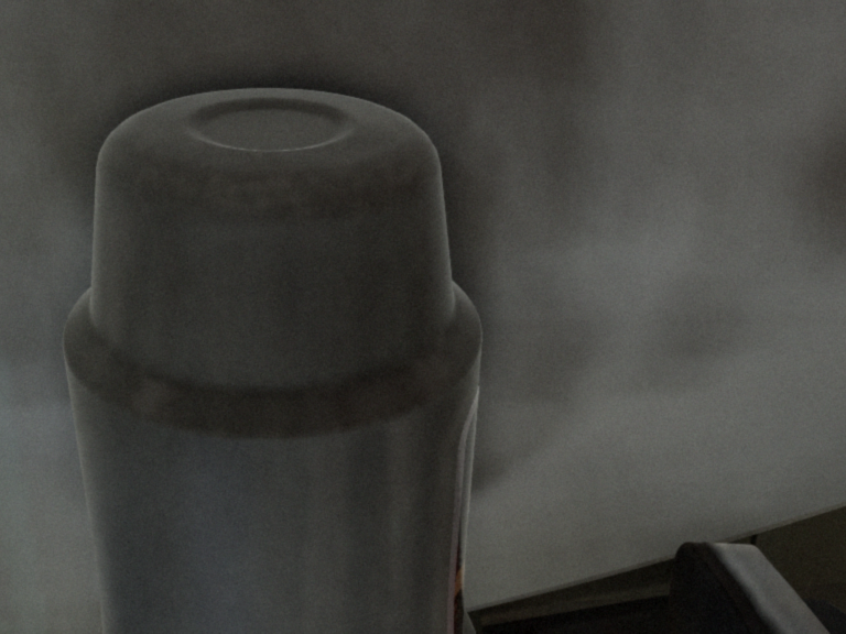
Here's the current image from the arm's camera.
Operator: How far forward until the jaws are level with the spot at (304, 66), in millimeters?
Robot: 8 mm
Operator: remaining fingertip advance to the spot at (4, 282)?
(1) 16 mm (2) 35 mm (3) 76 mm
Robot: (1) 16 mm
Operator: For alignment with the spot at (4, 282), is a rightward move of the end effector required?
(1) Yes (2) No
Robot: (2) No
